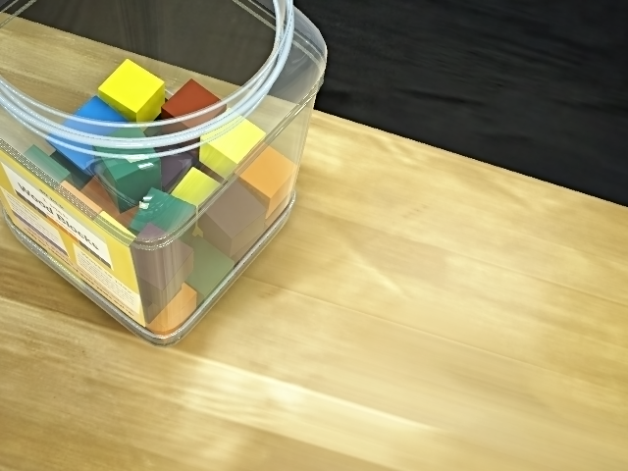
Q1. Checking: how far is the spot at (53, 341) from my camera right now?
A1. ~41.8 cm

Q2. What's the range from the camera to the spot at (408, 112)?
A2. ~142.0 cm

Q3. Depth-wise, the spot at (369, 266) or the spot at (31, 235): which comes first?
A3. the spot at (31, 235)

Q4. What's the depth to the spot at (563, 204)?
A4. ~50.2 cm

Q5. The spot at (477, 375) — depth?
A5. ~44.6 cm

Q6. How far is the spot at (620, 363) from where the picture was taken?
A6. ~46.2 cm

